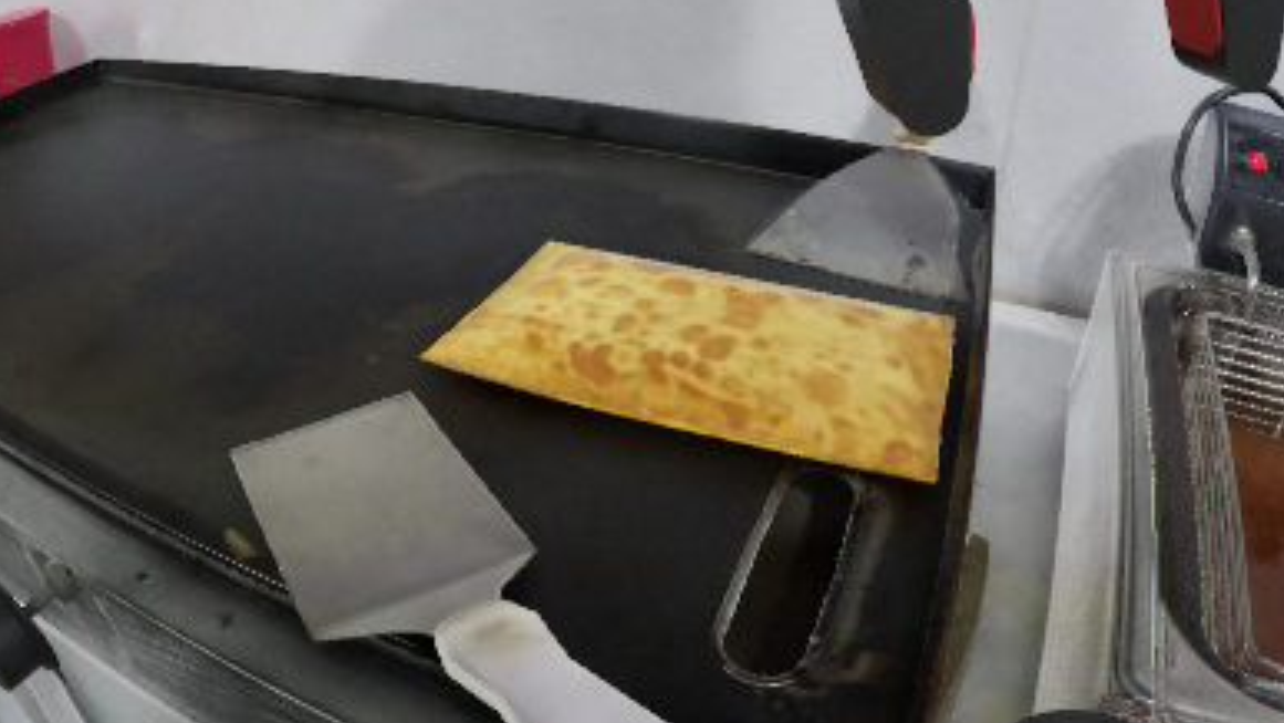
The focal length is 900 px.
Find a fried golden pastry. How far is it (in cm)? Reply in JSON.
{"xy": [642, 366], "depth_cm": 34.5}
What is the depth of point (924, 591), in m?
0.260
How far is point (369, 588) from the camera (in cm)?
26.7
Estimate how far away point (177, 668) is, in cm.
27.6
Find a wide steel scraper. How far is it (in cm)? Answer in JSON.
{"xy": [887, 194], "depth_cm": 48.7}
